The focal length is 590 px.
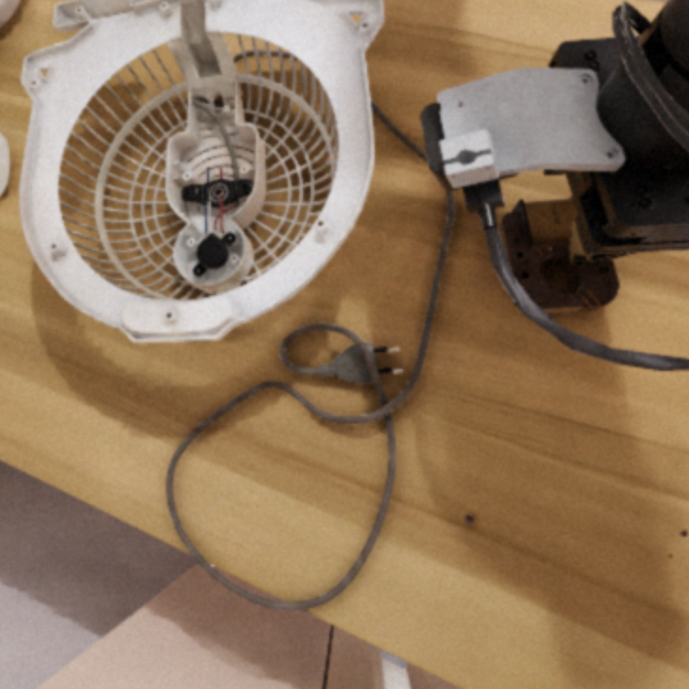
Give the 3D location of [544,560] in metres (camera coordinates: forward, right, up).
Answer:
(0.414, 0.105, -0.112)

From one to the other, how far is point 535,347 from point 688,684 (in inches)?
7.09

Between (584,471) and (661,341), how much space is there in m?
0.10

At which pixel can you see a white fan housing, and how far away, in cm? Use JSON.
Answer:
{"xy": [81, 64], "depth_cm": 37.7}

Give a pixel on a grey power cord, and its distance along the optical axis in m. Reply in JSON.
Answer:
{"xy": [352, 364], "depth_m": 0.410}

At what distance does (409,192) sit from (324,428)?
0.18 meters

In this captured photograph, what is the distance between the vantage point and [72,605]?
0.67 m

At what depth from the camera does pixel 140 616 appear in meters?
0.50

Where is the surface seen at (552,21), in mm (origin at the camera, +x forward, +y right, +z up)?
(461, 158, 257)

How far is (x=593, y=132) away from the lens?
278 mm

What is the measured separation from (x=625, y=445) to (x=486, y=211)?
0.20 metres

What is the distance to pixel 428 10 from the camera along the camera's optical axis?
0.46m

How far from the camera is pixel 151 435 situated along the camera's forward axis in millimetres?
422

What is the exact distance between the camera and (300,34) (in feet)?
1.20

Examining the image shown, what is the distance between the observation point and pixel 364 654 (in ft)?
2.22

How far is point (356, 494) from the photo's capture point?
418mm
